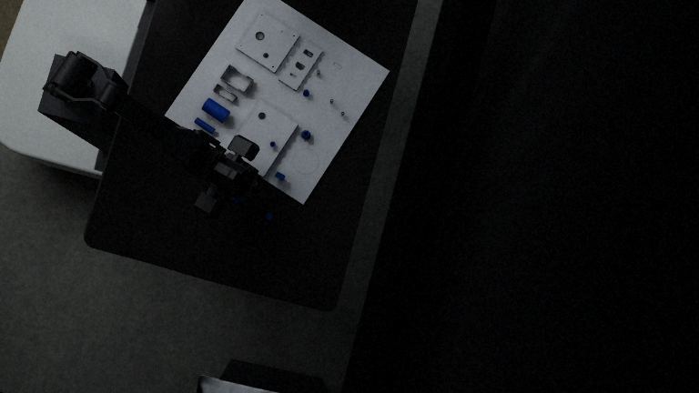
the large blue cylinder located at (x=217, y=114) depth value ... 165cm
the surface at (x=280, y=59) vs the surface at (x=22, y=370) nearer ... The surface at (x=280, y=59)
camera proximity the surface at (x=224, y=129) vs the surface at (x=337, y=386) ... The surface at (x=224, y=129)
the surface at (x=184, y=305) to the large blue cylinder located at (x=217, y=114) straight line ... 105cm
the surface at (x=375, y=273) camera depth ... 256cm
